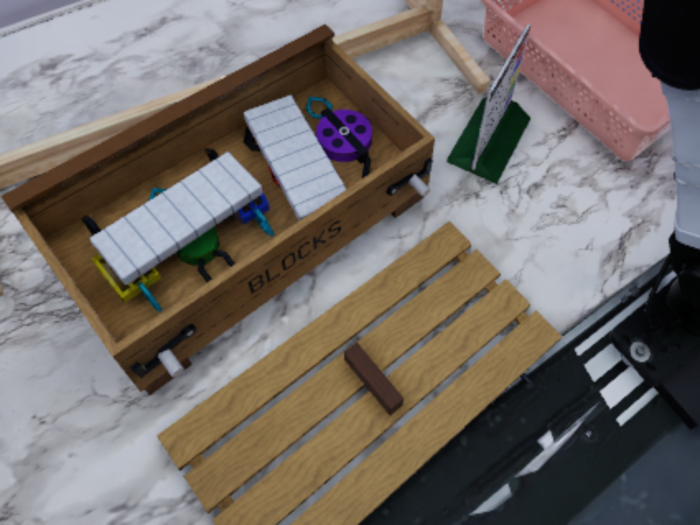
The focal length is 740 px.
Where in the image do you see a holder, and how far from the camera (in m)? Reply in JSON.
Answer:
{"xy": [494, 162], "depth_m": 0.865}

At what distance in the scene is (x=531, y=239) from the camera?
0.839 meters

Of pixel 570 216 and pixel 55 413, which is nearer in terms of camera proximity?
pixel 55 413

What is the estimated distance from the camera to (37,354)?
0.799 meters

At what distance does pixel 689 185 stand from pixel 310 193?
1.217 feet

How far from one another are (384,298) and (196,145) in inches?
10.36

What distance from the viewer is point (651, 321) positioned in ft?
2.517

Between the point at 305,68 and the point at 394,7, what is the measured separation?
24.2cm

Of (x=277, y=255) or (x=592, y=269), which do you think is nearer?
(x=277, y=255)

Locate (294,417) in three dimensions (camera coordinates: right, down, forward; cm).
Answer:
(-4.6, 14.0, 74.6)

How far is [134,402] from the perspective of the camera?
774mm

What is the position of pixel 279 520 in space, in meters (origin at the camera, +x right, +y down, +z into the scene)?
(-0.054, 0.219, 0.707)

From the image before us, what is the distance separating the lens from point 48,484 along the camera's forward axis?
2.445ft

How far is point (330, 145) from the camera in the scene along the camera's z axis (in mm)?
819

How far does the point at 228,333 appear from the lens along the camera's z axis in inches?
31.56

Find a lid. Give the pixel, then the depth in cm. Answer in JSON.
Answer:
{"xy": [214, 489], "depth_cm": 72.1}

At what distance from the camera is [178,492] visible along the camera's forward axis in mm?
737

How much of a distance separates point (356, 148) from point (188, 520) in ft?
1.273
